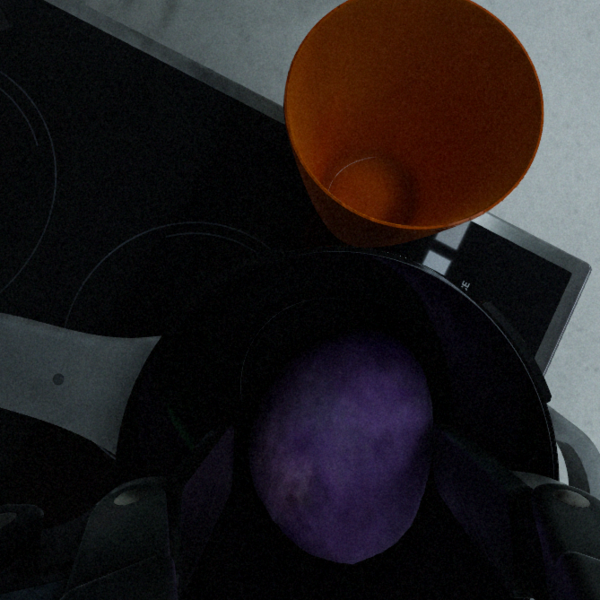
### distance camera the orange cup at <412, 118>
Round it.
5 inches

### Distance, the orange cup at <412, 118> to the purple toy at <347, 483>? Round it.
6 inches

### Give the depth of the purple toy at <347, 483> relative to the camera. Round it.
3 inches

### Please give distance of pixel <160, 321> from pixel <213, 156>. Round it.
4 inches

### the depth at pixel <213, 156>? Round it.
6 inches

